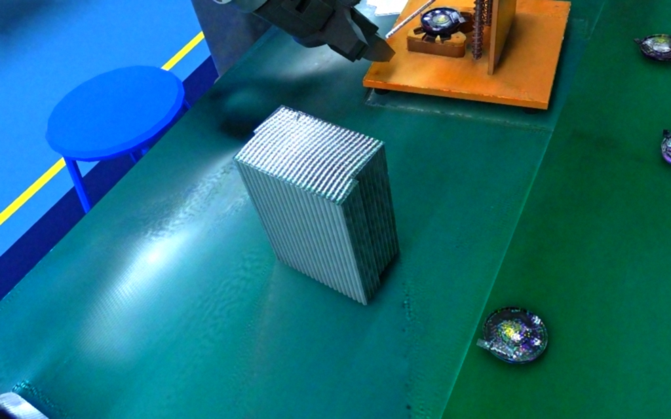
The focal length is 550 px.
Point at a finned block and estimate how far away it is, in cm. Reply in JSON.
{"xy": [317, 207], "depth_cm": 34.9}
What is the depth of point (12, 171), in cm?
180.2
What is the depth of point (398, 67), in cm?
57.6
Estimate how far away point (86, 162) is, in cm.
177.5
